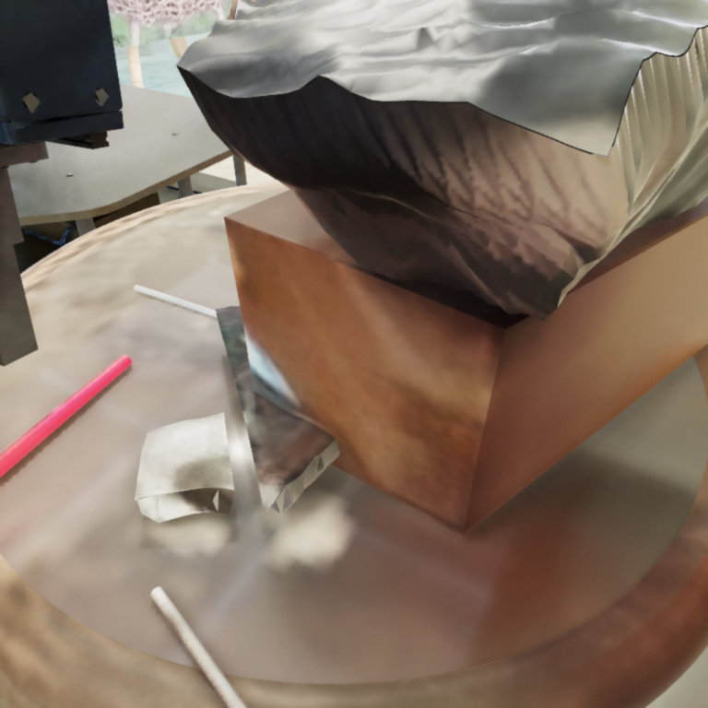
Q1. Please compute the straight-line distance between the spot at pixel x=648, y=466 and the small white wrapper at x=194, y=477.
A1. 228 millimetres.

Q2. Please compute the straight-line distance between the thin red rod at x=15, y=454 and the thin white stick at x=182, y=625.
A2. 133 millimetres.

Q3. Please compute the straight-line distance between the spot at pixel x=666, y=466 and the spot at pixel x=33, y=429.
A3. 331 millimetres.

